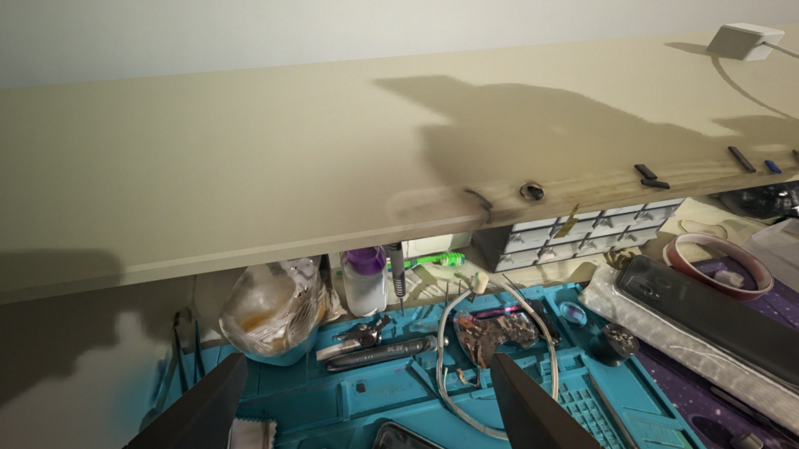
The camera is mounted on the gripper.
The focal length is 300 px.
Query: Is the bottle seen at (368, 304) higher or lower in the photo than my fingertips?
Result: higher
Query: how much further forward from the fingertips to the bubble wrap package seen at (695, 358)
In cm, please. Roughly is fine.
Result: 13 centimetres
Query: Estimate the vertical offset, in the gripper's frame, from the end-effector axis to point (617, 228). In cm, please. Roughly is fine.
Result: 6 centimetres down
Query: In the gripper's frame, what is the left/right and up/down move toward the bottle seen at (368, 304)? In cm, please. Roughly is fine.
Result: 1 centimetre to the left and 11 centimetres down
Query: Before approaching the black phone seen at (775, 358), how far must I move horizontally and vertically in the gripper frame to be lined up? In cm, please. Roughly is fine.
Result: 36 centimetres to the right and 14 centimetres down
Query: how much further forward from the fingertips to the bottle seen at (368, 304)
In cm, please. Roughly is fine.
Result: 17 centimetres
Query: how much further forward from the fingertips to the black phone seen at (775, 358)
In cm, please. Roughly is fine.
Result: 13 centimetres
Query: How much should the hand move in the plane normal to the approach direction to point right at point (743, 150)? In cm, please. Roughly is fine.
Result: 25 centimetres to the right and 5 centimetres up
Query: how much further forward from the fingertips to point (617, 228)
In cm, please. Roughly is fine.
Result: 23 centimetres
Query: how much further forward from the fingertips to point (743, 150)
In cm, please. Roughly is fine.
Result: 12 centimetres
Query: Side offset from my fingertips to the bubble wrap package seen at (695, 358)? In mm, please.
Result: 288 millimetres to the right
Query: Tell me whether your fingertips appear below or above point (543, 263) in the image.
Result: below
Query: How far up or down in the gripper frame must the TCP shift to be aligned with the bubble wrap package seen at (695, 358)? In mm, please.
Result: 138 millimetres down
